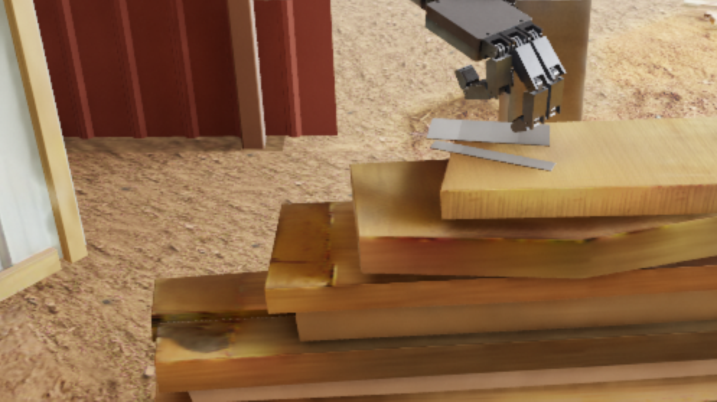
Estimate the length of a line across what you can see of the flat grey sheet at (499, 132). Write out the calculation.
Physical span ~ 16.3 cm
Opposite edges: (428, 128), (549, 135)
Span in the image = sqrt((549 - 428)**2 + (135 - 128)**2) = 121 px
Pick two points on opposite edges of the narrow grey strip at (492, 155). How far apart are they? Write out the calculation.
Physical span ~ 16.3 cm
Opposite edges: (431, 144), (552, 167)
Span in the image = sqrt((552 - 431)**2 + (167 - 144)**2) = 123 px
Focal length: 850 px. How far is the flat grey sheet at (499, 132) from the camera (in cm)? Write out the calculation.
Depth = focal length * physical span / span in the image = 850 * 16.3 / 121 = 114.5 cm
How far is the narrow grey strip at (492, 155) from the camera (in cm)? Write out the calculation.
Depth = focal length * physical span / span in the image = 850 * 16.3 / 123 = 112.6 cm
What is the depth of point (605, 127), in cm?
117.4
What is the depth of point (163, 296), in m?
1.121
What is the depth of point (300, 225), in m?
1.125
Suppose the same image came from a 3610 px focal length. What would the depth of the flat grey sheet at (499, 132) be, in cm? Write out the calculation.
Depth = focal length * physical span / span in the image = 3610 * 16.3 / 121 = 486.3 cm
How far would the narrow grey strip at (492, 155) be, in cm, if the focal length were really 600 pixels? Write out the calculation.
Depth = focal length * physical span / span in the image = 600 * 16.3 / 123 = 79.5 cm
